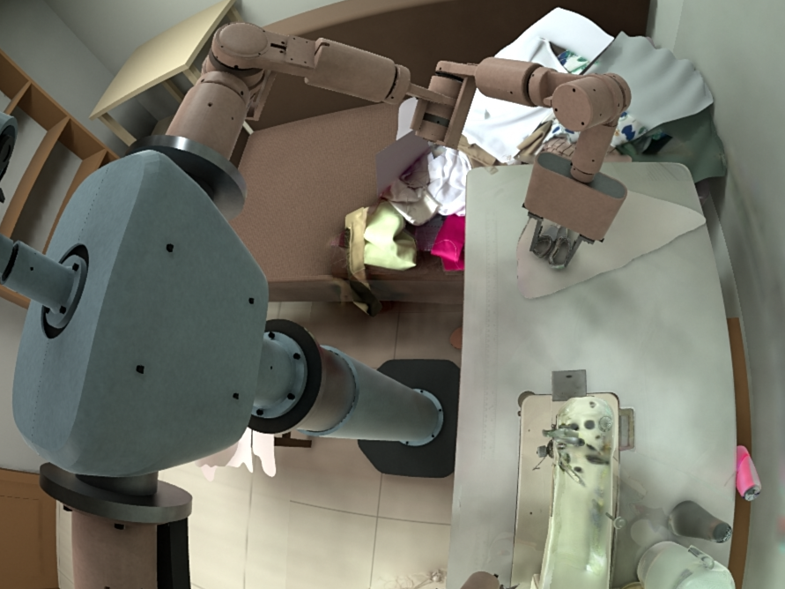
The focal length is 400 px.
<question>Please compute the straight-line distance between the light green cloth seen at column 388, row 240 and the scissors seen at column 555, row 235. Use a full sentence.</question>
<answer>The scissors seen at column 555, row 235 lie at a distance from the light green cloth seen at column 388, row 240 of about 56.5 cm.</answer>
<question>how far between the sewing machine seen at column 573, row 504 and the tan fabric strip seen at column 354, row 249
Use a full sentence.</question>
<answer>A straight line from the sewing machine seen at column 573, row 504 to the tan fabric strip seen at column 354, row 249 would be 106.7 cm long.</answer>
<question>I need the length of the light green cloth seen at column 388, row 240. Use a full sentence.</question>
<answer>The longest side of the light green cloth seen at column 388, row 240 is approximately 22.4 cm.</answer>
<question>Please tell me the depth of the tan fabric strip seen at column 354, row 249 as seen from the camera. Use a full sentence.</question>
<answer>In this image, the depth of the tan fabric strip seen at column 354, row 249 is roughly 132.4 cm.</answer>
